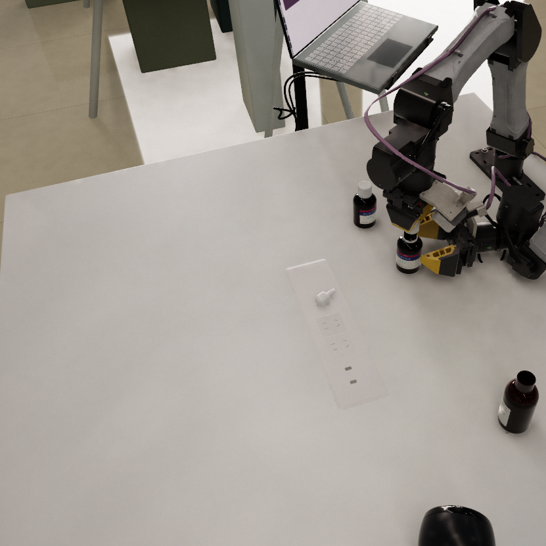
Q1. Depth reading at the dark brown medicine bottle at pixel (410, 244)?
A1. 45.5 inches.

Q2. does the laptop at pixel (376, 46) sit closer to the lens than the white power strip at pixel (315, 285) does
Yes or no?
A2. No

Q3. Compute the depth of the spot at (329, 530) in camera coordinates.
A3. The depth is 35.1 inches.

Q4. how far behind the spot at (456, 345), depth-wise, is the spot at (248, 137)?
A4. 69.6 inches farther.

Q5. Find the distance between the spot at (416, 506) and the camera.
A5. It's 35.4 inches away.

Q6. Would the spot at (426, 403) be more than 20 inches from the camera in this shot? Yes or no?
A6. Yes

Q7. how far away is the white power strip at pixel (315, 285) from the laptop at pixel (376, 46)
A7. Estimated: 28.1 inches.

